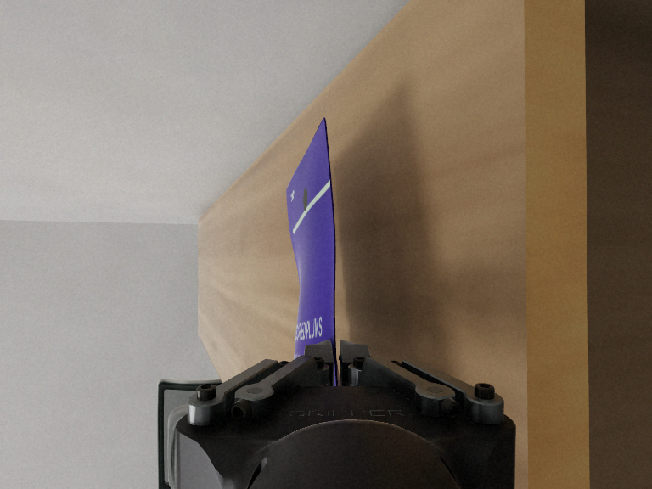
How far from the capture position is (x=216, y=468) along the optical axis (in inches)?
3.83

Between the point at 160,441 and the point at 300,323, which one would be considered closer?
the point at 300,323

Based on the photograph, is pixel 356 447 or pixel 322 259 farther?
pixel 322 259

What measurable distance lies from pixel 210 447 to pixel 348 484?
0.162 feet

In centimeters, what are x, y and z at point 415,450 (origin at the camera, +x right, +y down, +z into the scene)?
(1.8, 4.0, 8.0)

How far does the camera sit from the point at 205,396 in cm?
11.0

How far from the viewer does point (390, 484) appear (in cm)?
6.5

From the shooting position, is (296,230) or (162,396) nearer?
(296,230)

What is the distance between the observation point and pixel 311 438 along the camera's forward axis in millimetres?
82

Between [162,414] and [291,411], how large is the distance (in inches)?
66.55

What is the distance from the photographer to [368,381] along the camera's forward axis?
148mm

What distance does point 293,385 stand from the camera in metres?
0.133

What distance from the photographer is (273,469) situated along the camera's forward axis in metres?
0.079

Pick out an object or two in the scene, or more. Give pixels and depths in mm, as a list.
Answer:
- purple package [311, 186]: 270 mm

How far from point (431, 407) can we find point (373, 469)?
1.96 inches

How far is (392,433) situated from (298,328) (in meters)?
0.194

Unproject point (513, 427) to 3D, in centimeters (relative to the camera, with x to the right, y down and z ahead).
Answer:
(5.0, 4.9, 10.9)

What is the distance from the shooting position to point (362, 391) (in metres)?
0.132
